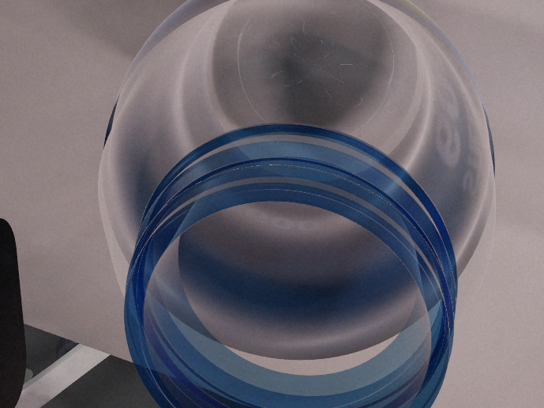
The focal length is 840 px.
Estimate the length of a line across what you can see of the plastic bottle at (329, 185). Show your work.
True size: about 5.5 cm
Edges: (98, 185), (494, 185)
Size in pixels = 494 - 98 = 396 px
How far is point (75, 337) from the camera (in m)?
0.32
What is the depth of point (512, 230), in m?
0.31
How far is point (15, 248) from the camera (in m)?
0.09
